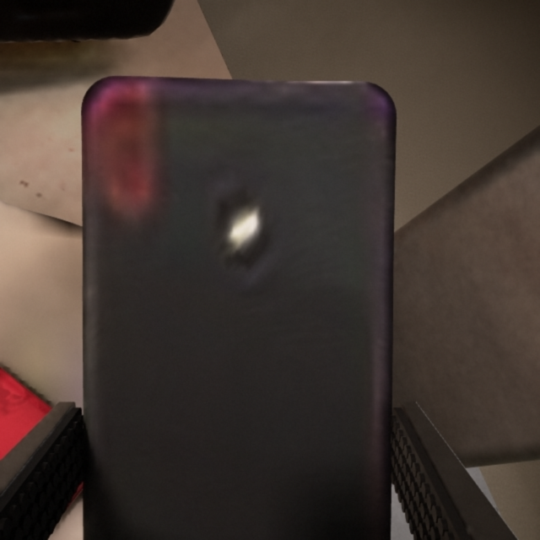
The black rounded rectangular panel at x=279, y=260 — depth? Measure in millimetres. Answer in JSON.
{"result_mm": 144}
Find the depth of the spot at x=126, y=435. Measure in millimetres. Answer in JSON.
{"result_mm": 146}
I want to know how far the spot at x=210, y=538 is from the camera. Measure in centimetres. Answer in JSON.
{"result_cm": 14.8}
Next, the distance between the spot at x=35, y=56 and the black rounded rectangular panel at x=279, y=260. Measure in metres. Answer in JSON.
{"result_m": 1.168}
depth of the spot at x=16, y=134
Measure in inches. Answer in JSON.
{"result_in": 40.9}
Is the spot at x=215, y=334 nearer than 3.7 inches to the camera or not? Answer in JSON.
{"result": false}
